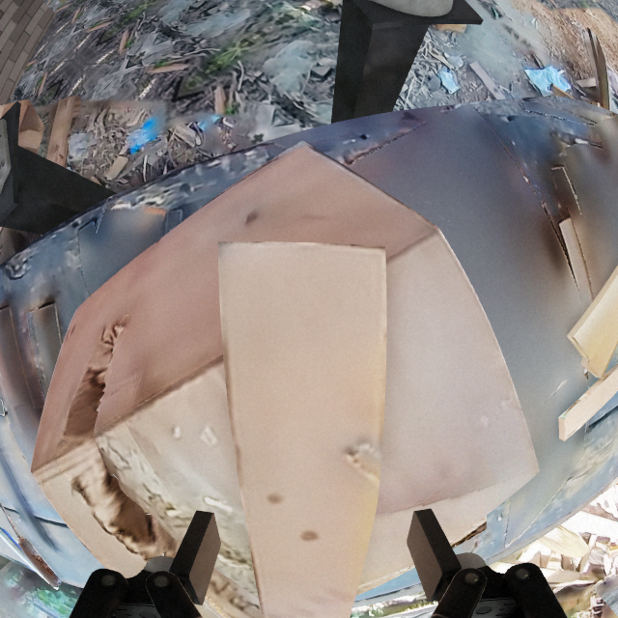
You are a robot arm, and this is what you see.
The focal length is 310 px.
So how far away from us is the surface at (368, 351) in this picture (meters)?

~0.120 m

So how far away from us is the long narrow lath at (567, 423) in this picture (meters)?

~0.284 m

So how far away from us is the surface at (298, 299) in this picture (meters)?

~0.119 m

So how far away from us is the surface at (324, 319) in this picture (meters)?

~0.120 m

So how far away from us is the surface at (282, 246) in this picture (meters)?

~0.118 m

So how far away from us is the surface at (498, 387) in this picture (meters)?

~0.133 m

